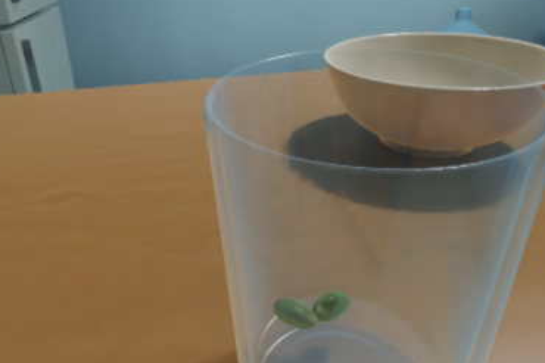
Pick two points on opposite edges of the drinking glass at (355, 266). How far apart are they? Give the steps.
Real span ≈ 5.8 cm
Edge pixels: (225, 266), (518, 266)
Span in the image = 518 - 225 = 293 px
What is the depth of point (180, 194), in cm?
26.8
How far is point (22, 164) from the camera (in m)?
0.320
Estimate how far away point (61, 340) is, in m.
0.173
